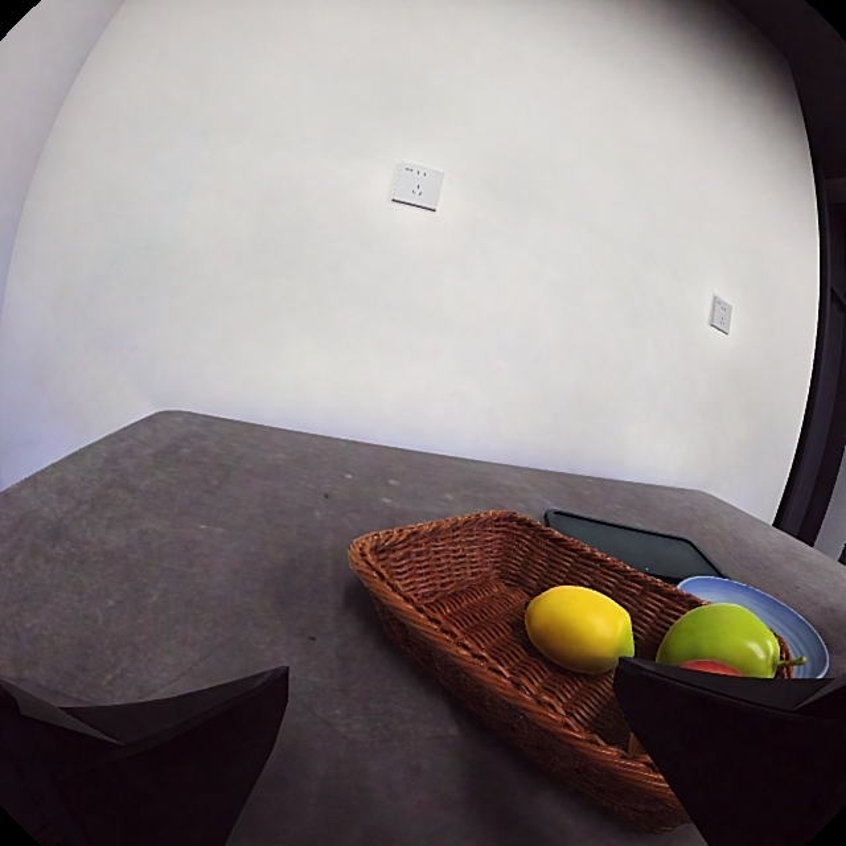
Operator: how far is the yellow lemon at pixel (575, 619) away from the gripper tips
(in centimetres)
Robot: 15.4
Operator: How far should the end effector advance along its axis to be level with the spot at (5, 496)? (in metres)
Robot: 0.135
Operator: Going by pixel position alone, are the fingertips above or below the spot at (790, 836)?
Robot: Above
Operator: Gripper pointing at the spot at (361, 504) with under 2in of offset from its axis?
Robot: Nope
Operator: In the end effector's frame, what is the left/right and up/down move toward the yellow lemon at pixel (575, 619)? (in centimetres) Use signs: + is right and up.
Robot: [+8.2, -3.3]
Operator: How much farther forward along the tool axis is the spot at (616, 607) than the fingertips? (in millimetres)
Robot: 129
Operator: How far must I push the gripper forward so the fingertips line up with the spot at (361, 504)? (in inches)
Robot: 14.8
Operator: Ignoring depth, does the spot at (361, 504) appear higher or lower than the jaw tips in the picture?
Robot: Higher
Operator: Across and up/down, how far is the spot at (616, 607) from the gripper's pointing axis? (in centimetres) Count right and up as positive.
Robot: [+11.1, -3.0]
